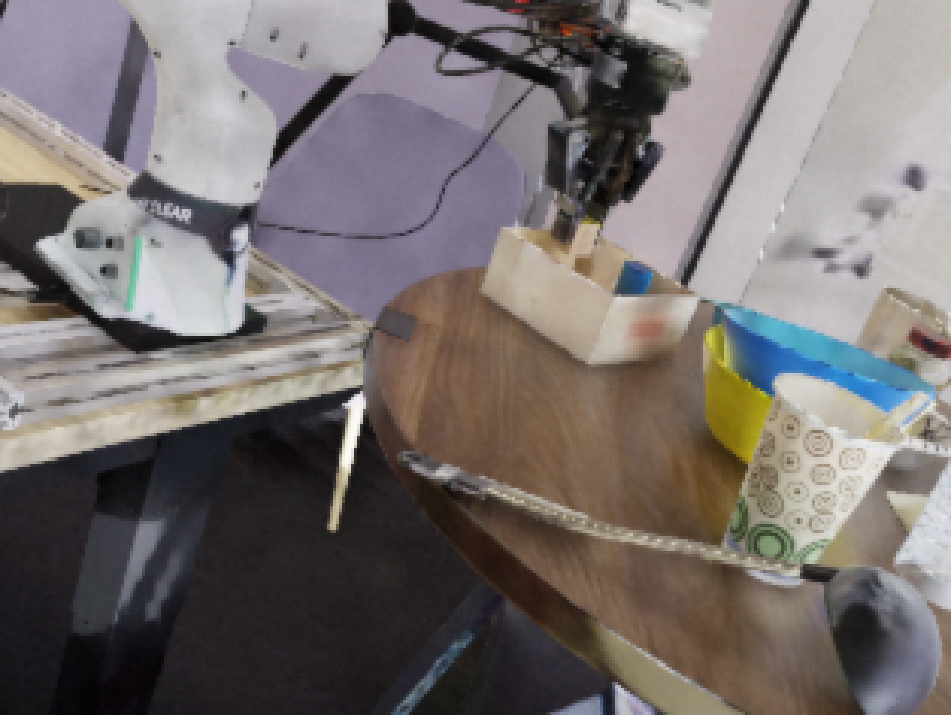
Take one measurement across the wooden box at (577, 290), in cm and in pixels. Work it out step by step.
Physical size ~ 18.7 cm
Endpoints: (497, 243), (678, 350)
Size in the image = sqrt((678 - 497)**2 + (350 - 243)**2) = 210 px
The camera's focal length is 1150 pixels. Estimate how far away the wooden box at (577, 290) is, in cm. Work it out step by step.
Distance = focal length * physical size / size in the image = 1150 * 18.7 / 210 = 102.4 cm
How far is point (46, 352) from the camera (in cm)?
110.0
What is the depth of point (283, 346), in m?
1.272
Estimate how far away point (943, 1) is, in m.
2.427
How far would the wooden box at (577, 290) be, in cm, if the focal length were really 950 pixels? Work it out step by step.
Distance = focal length * physical size / size in the image = 950 * 18.7 / 210 = 84.6 cm
